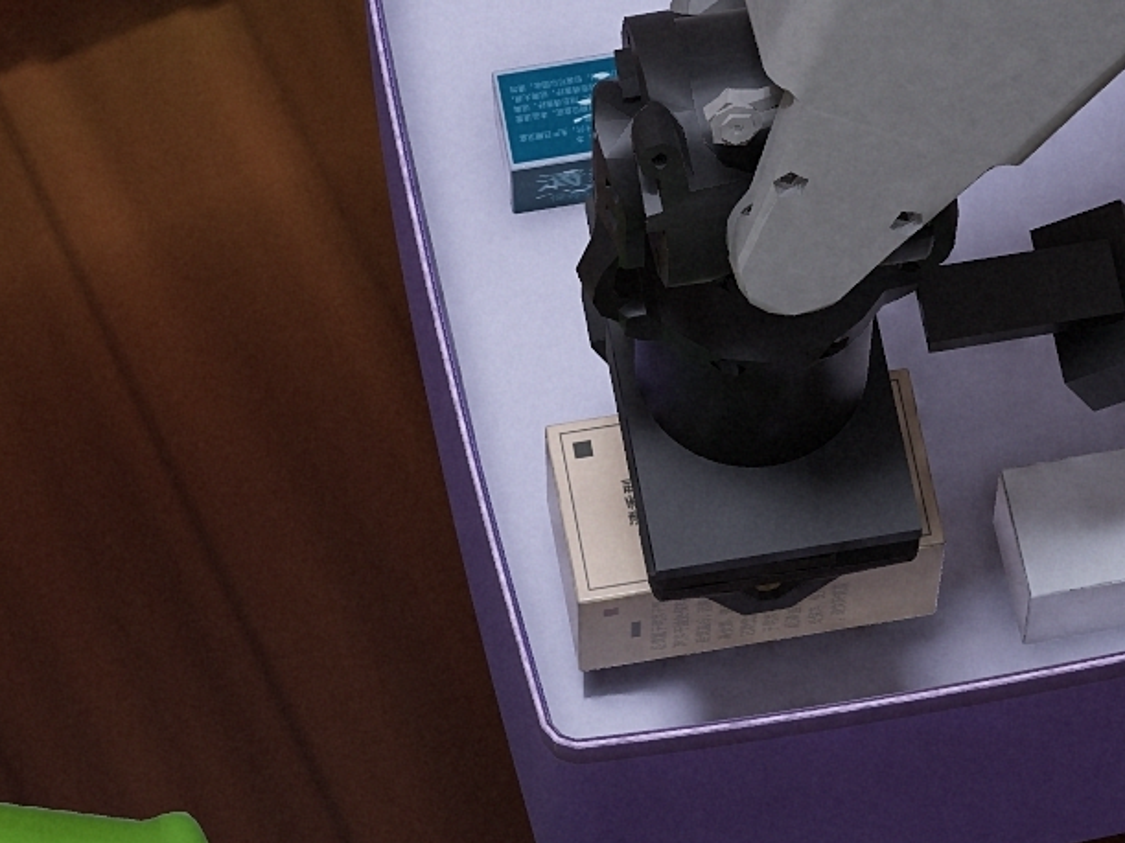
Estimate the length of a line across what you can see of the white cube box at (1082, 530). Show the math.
Actual size: about 4.9 cm
Edges: (1069, 458), (1101, 631)
Size in pixels = sqrt((1101 - 1069)^2 + (631 - 458)^2) = 176 px
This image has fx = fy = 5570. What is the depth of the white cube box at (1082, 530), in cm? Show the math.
Depth = focal length * actual size / size in pixels = 5570 * 4.9 / 176 = 155.1 cm
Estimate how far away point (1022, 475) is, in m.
1.469
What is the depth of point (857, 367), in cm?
132.9
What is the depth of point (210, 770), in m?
2.004
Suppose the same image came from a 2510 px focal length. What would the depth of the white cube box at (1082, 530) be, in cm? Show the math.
Depth = focal length * actual size / size in pixels = 2510 * 4.9 / 176 = 69.9 cm
